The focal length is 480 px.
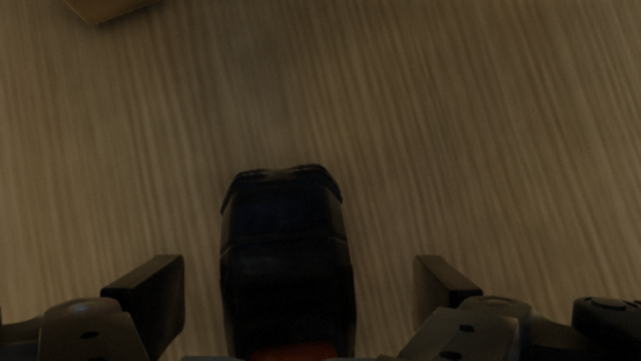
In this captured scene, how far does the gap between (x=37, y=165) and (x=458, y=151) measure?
0.549ft

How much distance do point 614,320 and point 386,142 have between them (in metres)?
0.121

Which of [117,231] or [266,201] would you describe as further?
[117,231]

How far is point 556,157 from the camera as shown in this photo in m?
0.192

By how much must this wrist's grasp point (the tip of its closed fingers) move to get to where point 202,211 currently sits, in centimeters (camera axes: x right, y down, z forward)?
(-4.0, -1.8, 4.5)

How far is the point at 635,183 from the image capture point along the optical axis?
7.51 inches

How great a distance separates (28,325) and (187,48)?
13.3 centimetres

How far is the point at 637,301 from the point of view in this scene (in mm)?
88

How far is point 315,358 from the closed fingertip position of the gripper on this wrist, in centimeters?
3.4

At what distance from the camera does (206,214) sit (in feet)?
0.618

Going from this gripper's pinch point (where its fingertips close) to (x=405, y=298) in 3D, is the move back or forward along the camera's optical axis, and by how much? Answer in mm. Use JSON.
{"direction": "forward", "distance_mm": 40}

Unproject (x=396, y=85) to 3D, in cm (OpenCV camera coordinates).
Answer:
(3.1, -3.9, 19.6)

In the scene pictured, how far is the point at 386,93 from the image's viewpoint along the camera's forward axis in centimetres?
19.5

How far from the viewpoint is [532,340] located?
3.42 inches

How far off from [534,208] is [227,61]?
136mm

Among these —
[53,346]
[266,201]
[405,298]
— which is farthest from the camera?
[405,298]

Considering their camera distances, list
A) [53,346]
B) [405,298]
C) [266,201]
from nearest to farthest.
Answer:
[53,346], [266,201], [405,298]

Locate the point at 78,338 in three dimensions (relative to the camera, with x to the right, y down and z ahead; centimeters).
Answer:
(-3.3, 2.1, 6.5)

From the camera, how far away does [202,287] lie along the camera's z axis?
184 millimetres

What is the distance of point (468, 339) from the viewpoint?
0.063m

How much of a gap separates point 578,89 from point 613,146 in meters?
0.027

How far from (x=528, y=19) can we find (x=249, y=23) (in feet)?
0.380

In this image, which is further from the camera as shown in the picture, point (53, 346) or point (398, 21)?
point (398, 21)

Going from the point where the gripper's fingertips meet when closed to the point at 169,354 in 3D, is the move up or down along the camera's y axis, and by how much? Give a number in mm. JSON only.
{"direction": "down", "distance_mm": 35}

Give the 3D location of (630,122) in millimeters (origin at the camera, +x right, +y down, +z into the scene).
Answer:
(125, -23, 194)

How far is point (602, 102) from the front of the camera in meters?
0.195

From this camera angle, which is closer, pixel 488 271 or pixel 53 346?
pixel 53 346
